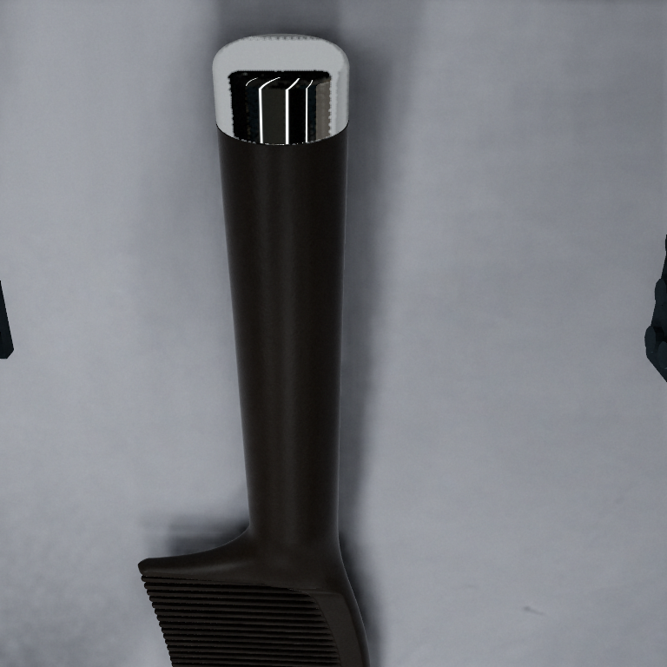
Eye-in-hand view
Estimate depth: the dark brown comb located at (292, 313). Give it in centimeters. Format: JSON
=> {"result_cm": 11.5}
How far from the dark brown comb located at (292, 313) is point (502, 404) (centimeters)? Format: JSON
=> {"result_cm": 5.9}
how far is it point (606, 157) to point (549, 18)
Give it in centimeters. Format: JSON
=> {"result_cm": 2.5}
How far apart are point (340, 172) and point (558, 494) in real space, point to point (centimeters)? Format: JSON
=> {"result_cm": 9.8}
